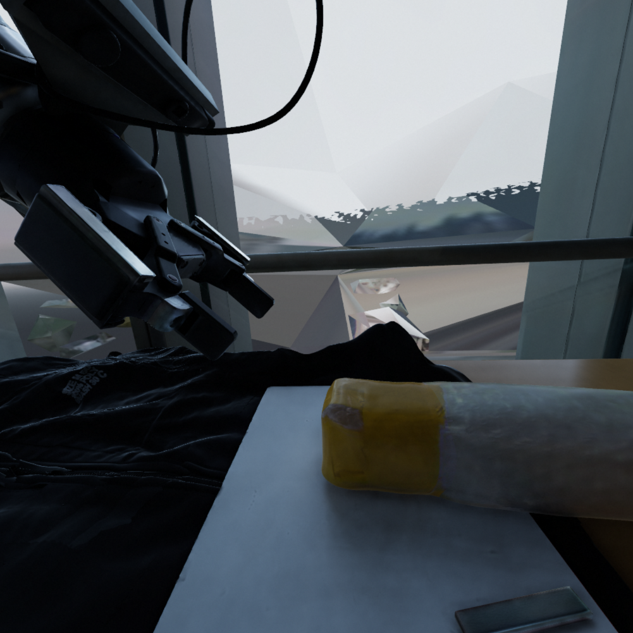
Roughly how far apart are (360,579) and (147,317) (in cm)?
17.0

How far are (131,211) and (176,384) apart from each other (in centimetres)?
24.3

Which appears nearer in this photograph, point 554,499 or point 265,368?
point 554,499

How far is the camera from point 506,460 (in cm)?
15.4

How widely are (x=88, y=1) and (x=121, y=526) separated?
0.909ft

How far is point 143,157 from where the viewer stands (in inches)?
18.44

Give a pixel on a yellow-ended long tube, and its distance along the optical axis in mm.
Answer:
(511, 460), 154 mm

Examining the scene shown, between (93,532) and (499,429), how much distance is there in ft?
0.829

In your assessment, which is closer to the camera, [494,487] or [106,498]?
[494,487]

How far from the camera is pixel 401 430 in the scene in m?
0.166

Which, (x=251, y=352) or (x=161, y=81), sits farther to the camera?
(x=251, y=352)

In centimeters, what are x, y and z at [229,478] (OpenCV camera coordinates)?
(-6.5, 12.0, 19.9)

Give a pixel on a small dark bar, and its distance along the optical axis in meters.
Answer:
[570, 611], 0.118 meters

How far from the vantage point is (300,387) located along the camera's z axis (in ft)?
1.067

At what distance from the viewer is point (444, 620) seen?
0.120 m

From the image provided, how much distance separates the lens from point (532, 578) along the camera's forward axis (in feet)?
0.438

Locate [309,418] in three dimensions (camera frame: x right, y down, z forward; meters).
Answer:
(-0.007, 0.101, 0.266)

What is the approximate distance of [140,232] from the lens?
0.156m

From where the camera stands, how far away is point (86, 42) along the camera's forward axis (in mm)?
125
